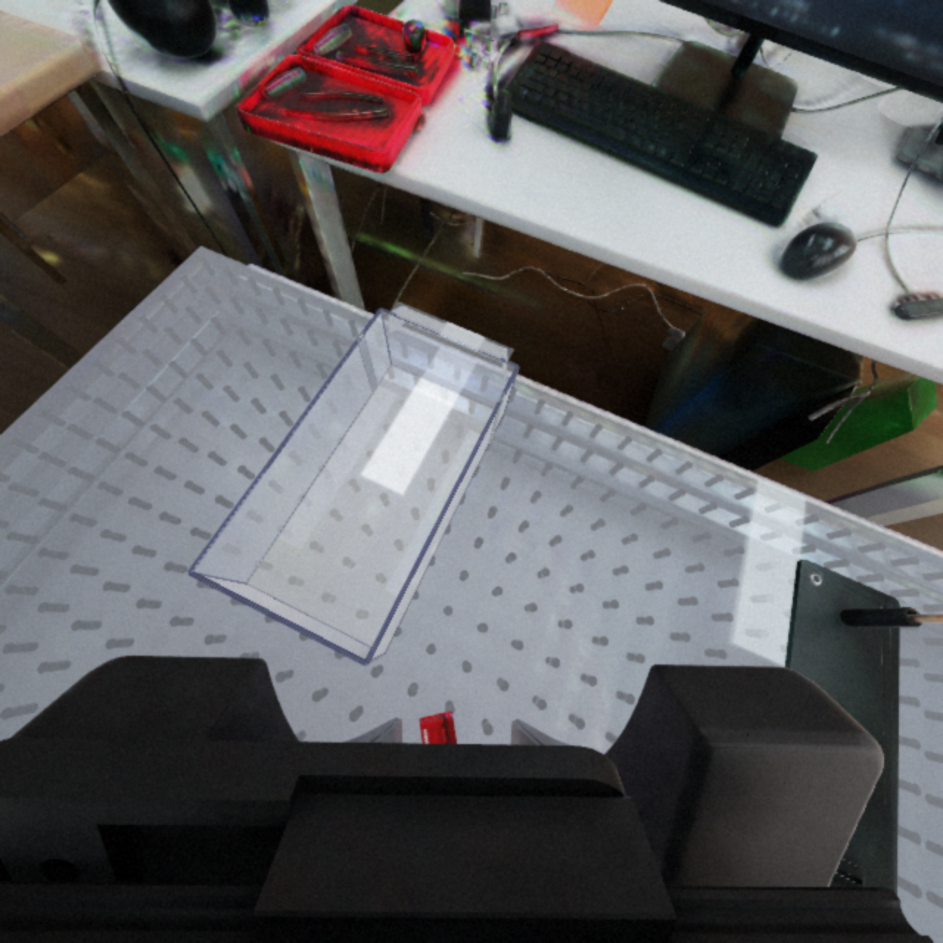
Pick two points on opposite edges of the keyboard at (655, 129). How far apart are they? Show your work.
Actual span ≈ 43.1 cm
Endpoints: (517, 70), (799, 191)
Span in pixels = √((799 - 517)² + (191 - 70)²) = 307 px
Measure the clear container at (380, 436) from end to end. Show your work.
Actual span ≈ 20.6 cm
Endpoints: (280, 623), (438, 318)
Span in pixels = √((438 - 280)² + (623 - 318)²) = 343 px
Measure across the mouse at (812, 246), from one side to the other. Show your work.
Actual span ≈ 6.7 cm
Endpoints: (798, 232), (836, 271)
Span in pixels = √((836 - 798)² + (271 - 232)²) = 54 px
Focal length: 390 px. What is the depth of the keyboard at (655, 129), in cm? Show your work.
Distance from the camera = focal length × actual span / span in pixels = 390 × 43.1 / 307 = 54.8 cm
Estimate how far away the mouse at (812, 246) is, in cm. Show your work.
Distance from the camera = focal length × actual span / span in pixels = 390 × 6.7 / 54 = 48.4 cm
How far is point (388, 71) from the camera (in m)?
0.548
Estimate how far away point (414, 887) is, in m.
0.028
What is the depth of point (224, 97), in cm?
53.4
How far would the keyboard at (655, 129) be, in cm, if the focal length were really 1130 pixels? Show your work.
Distance from the camera = focal length × actual span / span in pixels = 1130 × 43.1 / 307 = 158.6 cm
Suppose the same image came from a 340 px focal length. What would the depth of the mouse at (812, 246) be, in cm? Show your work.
Distance from the camera = focal length × actual span / span in pixels = 340 × 6.7 / 54 = 42.2 cm
